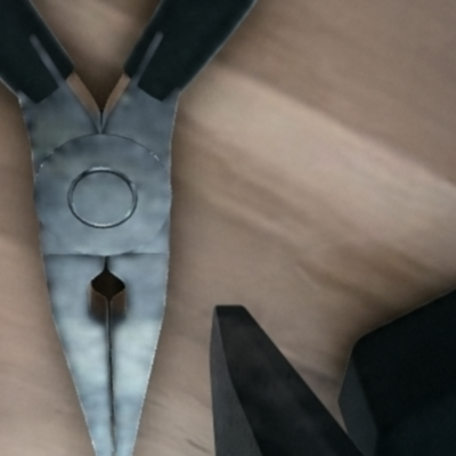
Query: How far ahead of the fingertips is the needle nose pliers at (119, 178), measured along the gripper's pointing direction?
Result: 24 mm
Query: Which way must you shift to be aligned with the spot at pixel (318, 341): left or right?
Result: right
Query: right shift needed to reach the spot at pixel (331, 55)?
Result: yes
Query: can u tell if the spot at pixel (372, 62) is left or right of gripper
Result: right
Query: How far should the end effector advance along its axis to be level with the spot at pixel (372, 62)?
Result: 37 mm
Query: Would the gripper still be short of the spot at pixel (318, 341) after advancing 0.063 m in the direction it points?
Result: no
